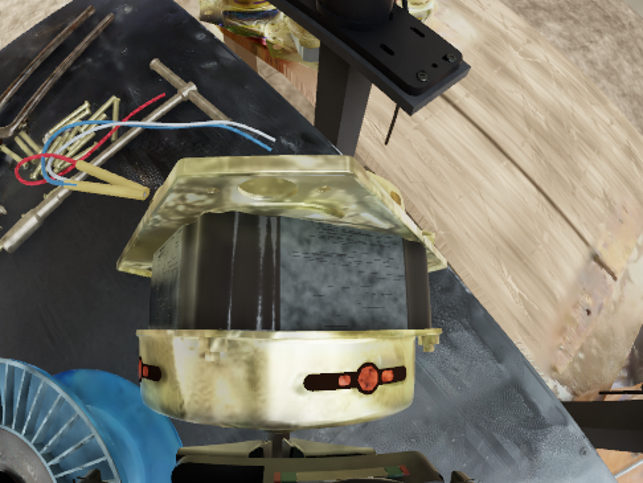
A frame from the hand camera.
Tell me how far it is between point 271,277 and point 216,174. [cm] A rough figure will do.
Answer: 4 cm
How far into the scene is point 82,15, counting from the camera?
Options: 22 cm | 15 cm | 31 cm | 11 cm
Answer: 31 cm
how far away is point 37,225 from the camera in this shot
Options: 48 cm | 99 cm | 12 cm | 24 cm
Answer: 24 cm
What's the distance from my viewpoint to point 216,174?
Options: 16 cm | 29 cm | 52 cm | 9 cm
Answer: 9 cm
